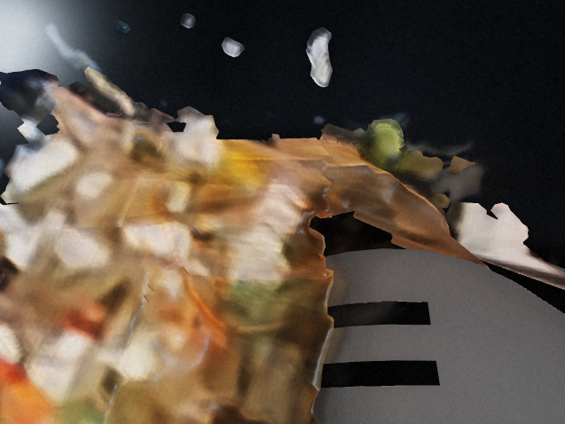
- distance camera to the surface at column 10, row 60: 14 centimeters.
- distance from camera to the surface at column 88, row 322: 13 centimeters.
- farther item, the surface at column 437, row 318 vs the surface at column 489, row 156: The surface at column 489, row 156.
